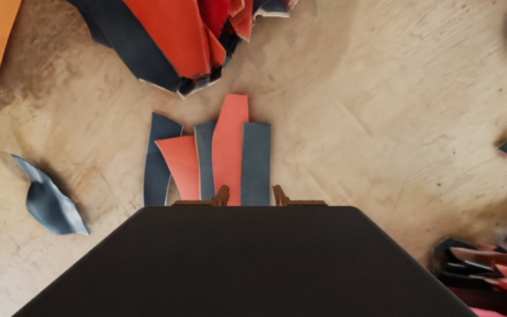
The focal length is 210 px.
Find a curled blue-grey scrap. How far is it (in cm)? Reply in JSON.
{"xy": [45, 202], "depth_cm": 24.5}
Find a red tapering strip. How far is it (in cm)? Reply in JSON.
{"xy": [175, 149], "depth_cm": 19.8}
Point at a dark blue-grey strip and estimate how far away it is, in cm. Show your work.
Location: (250, 168)
Endpoints: (241, 163), (269, 164)
Size in the image = sqrt((269 - 241)^2 + (164 - 163)^2) = 28 px
True size: about 2.8 cm
Distance = focal length * true size / size in the image = 210 * 2.8 / 28 = 21.0 cm
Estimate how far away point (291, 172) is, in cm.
20.8
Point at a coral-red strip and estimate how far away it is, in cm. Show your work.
Location: (226, 162)
Endpoints: (212, 147), (241, 150)
Size in the image = sqrt((241 - 212)^2 + (150 - 147)^2) = 29 px
True size: about 2.9 cm
Distance = focal length * true size / size in the image = 210 * 2.9 / 29 = 21.0 cm
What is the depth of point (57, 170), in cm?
24.1
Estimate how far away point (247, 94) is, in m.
0.195
